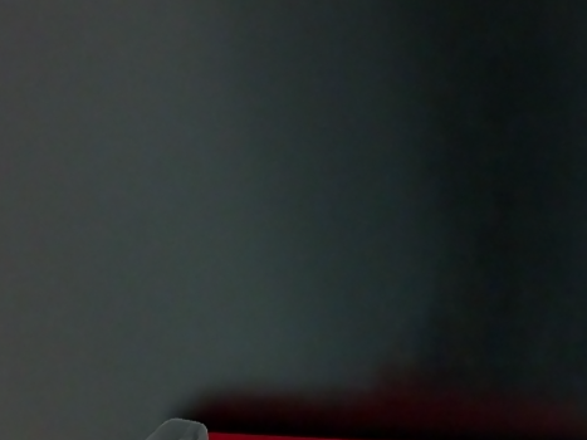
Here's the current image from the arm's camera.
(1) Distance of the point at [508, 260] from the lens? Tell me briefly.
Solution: Approximately 201 mm.
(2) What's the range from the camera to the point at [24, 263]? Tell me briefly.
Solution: 258 mm from the camera.
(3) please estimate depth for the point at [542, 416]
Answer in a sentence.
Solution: That's 206 mm.
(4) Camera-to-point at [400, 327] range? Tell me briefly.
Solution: Roughly 217 mm.
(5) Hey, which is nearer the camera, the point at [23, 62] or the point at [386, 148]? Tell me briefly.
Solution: Should be the point at [386, 148].
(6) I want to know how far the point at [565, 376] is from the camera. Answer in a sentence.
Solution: Its depth is about 201 mm.
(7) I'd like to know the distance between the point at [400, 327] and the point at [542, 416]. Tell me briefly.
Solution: Roughly 64 mm.
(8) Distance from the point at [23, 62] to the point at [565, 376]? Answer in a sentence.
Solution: I get 232 mm.
